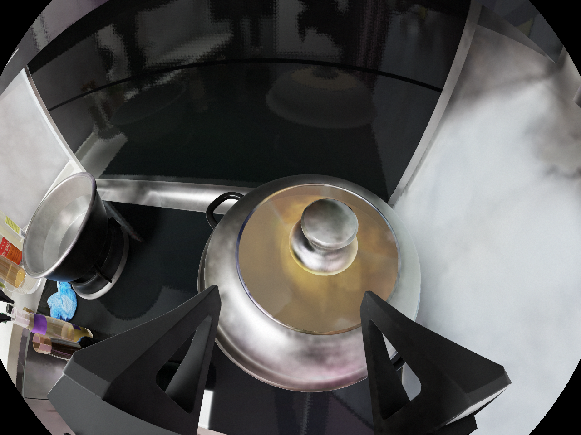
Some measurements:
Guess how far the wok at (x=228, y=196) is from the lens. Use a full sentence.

Along the camera's viewing axis, the wok at (x=228, y=196) is 32.2 cm out.

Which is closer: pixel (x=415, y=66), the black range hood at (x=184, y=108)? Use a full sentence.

Between pixel (x=415, y=66) and the black range hood at (x=184, y=108), the one closer to the camera is pixel (x=415, y=66).

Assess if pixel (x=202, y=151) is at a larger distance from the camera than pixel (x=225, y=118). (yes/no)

Yes

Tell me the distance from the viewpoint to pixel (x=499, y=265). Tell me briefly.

The camera sees pixel (x=499, y=265) at a depth of 15.6 cm.

